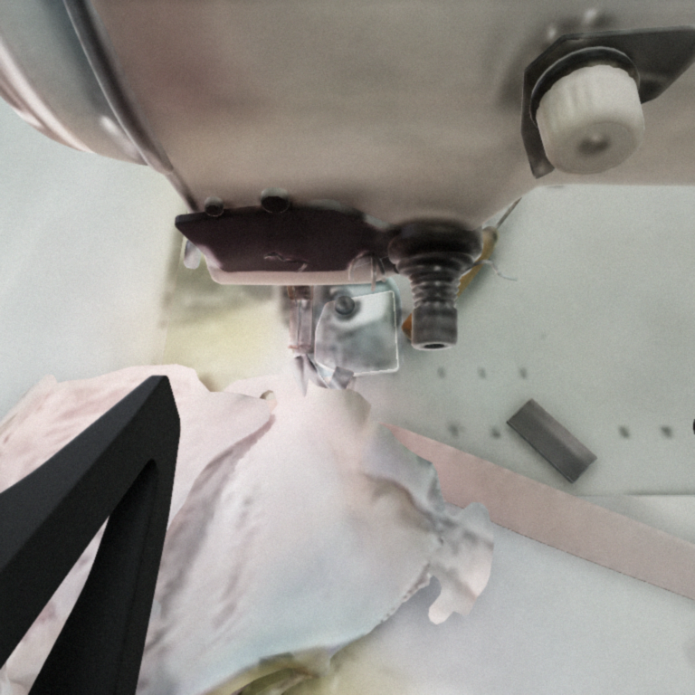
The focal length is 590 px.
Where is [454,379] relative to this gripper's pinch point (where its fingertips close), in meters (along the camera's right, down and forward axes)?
(0.032, 0.005, 0.163)

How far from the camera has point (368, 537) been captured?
22.1cm

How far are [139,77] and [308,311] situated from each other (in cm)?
18.6

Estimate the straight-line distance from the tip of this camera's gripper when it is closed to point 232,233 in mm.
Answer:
81

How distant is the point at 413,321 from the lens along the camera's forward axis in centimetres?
16.7

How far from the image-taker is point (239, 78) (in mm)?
104

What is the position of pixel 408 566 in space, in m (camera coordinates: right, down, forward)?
(0.021, 0.076, 0.204)

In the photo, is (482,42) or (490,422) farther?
(490,422)

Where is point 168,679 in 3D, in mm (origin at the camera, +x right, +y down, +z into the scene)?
(-60, 111, 199)

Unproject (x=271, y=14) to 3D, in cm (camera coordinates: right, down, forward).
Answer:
(-1.2, -5.2, 9.3)

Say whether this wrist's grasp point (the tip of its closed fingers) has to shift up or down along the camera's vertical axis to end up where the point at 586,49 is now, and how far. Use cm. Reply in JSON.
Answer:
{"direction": "up", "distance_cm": 5.4}

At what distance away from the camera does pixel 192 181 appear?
5.66 inches

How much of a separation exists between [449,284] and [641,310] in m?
0.17

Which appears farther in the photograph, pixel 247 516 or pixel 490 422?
pixel 490 422

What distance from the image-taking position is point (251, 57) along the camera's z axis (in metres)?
0.10

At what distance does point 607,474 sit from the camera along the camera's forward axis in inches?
9.94

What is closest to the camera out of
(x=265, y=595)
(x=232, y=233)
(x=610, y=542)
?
(x=232, y=233)

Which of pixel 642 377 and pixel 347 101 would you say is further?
pixel 642 377

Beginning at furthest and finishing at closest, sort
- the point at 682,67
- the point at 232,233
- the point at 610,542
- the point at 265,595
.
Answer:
1. the point at 610,542
2. the point at 265,595
3. the point at 232,233
4. the point at 682,67

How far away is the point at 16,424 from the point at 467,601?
177 millimetres

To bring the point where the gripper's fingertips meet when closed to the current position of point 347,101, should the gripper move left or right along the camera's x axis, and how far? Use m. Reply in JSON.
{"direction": "left", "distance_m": 0.017}

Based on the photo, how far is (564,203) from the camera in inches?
12.60

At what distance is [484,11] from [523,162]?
4.1 cm

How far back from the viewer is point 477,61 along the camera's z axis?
0.10m

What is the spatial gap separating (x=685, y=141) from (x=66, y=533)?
0.424 feet

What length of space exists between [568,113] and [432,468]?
0.12m

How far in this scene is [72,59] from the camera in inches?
3.98
